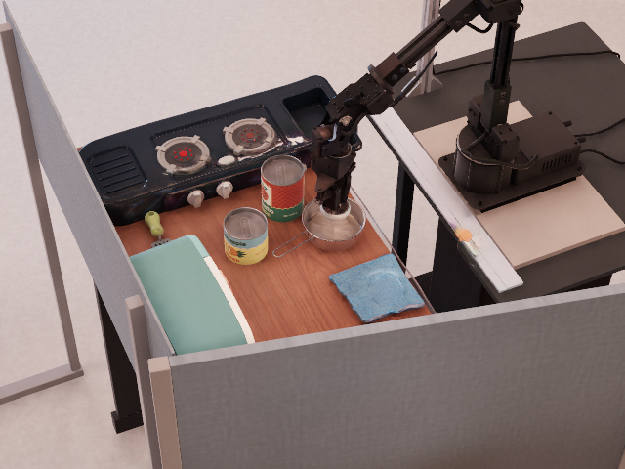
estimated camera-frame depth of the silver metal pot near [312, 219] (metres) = 1.93
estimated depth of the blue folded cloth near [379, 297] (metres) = 1.82
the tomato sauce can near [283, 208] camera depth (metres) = 1.91
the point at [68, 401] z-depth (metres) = 2.57
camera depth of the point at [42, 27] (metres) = 3.40
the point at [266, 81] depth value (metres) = 3.26
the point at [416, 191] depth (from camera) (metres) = 2.99
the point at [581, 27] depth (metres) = 2.28
